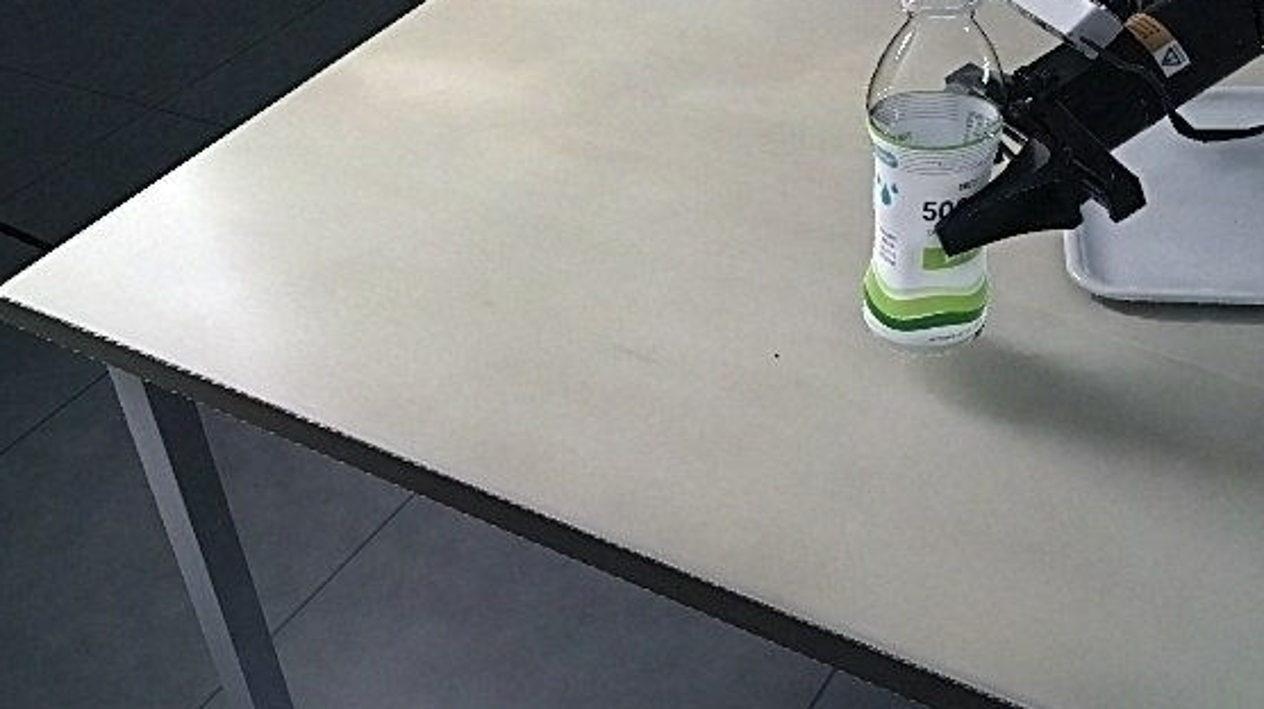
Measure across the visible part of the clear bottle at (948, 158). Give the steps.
True span: about 6.1 cm
Edge pixels: (875, 158), (993, 159)
Apparent span = sqrt((993 - 875)^2 + (159 - 158)^2) = 118 px
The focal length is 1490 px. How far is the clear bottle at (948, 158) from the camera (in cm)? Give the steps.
Distance from the camera = focal length * true span / apparent span = 1490 * 6.1 / 118 = 77.0 cm
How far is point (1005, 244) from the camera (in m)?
0.972
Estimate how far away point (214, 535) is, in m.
1.224
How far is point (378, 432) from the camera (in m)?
0.898
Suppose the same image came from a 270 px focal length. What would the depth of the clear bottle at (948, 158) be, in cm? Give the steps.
Distance from the camera = focal length * true span / apparent span = 270 * 6.1 / 118 = 14.0 cm
